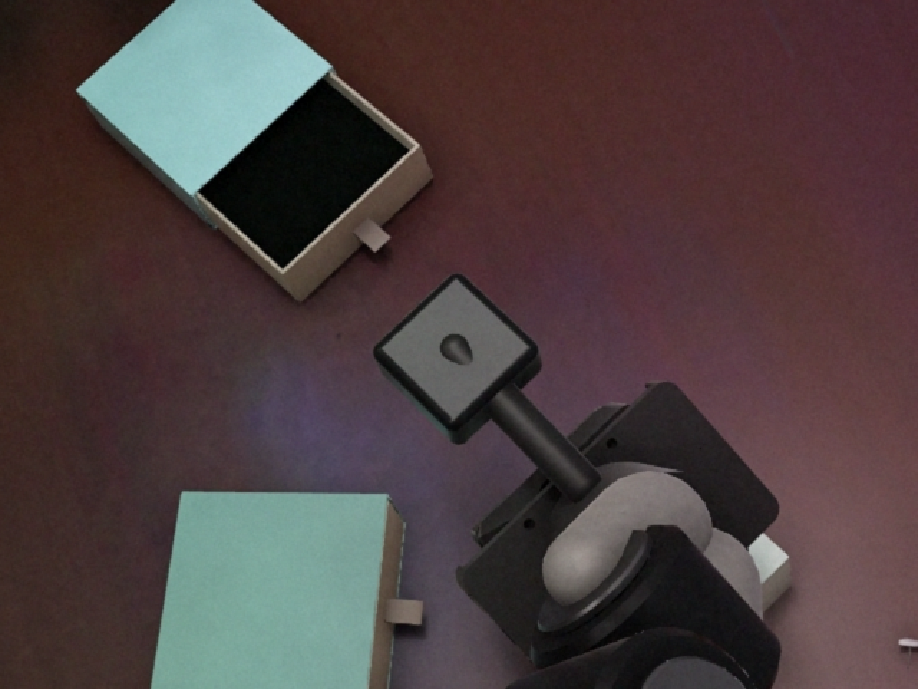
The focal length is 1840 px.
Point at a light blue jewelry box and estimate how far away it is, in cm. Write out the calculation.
Position in the image: (198, 61)
Edges: (192, 209), (325, 61)
Span in the image = sqrt((325 - 192)**2 + (209 - 61)**2) = 199 px
True span ~ 9.5 cm
Depth = focal length * true span / span in the image = 1840 * 9.5 / 199 = 87.8 cm
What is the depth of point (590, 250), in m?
0.850
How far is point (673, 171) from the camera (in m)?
0.859
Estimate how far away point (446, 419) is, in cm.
60.6
